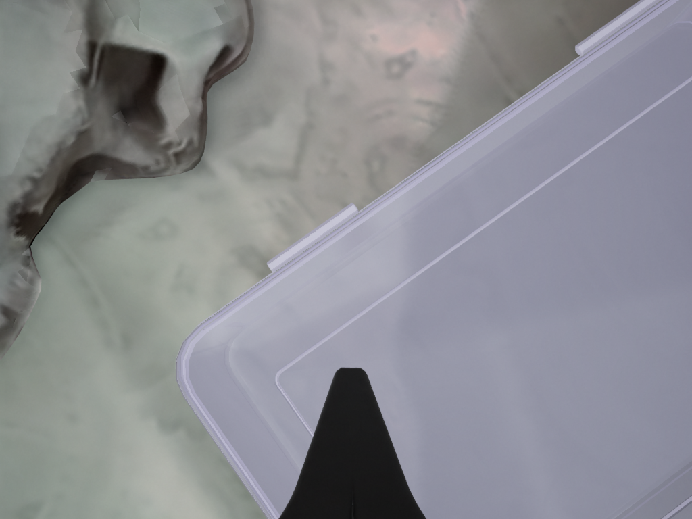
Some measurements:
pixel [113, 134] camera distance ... 0.167 m
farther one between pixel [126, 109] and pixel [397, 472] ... pixel [126, 109]
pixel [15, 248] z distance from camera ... 0.172 m
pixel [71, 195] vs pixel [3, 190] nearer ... pixel [3, 190]
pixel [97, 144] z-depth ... 0.166 m
